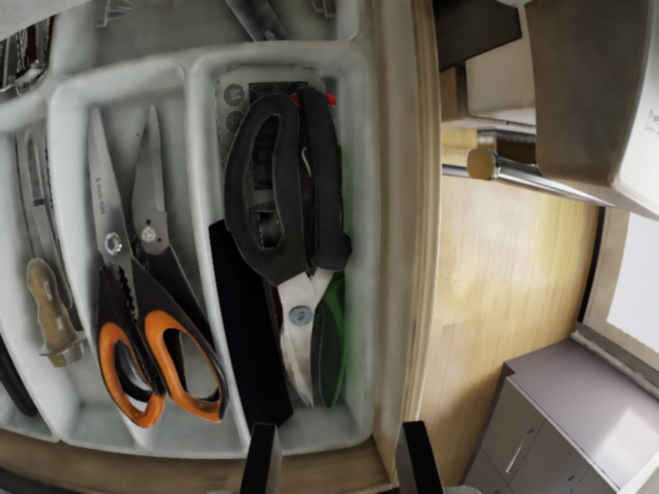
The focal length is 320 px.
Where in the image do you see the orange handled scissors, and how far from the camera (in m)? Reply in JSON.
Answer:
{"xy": [106, 210], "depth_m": 0.159}

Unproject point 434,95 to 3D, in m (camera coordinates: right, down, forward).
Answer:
(0.044, -0.064, 0.118)

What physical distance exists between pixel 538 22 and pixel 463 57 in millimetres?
59

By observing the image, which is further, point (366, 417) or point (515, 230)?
point (515, 230)

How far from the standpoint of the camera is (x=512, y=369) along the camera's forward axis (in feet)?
4.112

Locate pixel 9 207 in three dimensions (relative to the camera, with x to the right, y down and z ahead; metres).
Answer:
(-0.253, -0.031, 0.157)

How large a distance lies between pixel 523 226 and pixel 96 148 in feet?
4.444

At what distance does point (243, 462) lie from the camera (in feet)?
0.683

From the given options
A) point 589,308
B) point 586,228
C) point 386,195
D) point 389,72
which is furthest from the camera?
point 589,308

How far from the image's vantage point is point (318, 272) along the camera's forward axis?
203mm

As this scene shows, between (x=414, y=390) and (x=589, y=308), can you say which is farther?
(x=589, y=308)

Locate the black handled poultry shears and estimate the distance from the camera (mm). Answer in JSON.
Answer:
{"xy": [314, 152], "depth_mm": 167}

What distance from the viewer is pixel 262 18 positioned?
0.159 meters

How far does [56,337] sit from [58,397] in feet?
0.278

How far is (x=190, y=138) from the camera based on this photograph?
143 mm

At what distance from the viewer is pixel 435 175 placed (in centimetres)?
12.8

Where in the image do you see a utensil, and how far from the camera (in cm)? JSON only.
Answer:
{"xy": [58, 331], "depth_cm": 17.0}

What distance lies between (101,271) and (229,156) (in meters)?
0.107

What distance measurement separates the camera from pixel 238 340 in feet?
0.625

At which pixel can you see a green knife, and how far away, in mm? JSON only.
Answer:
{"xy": [330, 304], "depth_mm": 220}

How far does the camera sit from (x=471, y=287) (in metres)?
1.154
